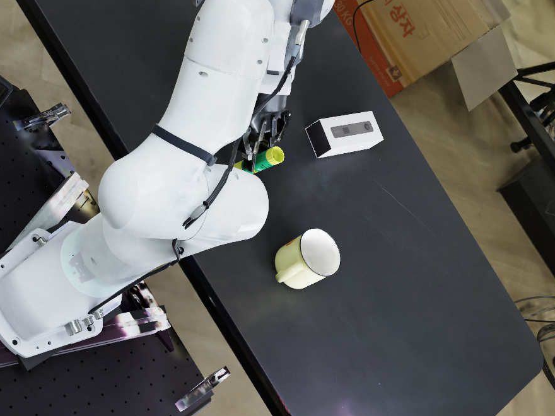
Q: Which is the far one, point (85, 324) or point (426, 278)? Use a full sentence.
A: Between point (426, 278) and point (85, 324), the one that lies farther from the camera is point (426, 278).
Q: Is the distance from the camera to point (463, 405) smaller than the distance from the camera to point (508, 149)?
A: Yep.
Q: the depth at point (350, 307)? A rough figure will do. Use a full sentence.
A: The picture puts point (350, 307) at a depth of 2.6 m.
Q: Give me the range from the camera to the yellow mug at (299, 261). A rough figure will do. Use a full sentence.
A: Relative to the camera, the yellow mug at (299, 261) sits at a depth of 2.5 m.
Q: Give the depth of point (429, 327) relative to the camera. A rough figure will do. Use a full sentence.
A: The estimated depth of point (429, 327) from the camera is 2.8 m.
Q: Point (359, 127) — depth? A rough figure will do. Use a full sentence.
A: The estimated depth of point (359, 127) from the camera is 2.8 m.
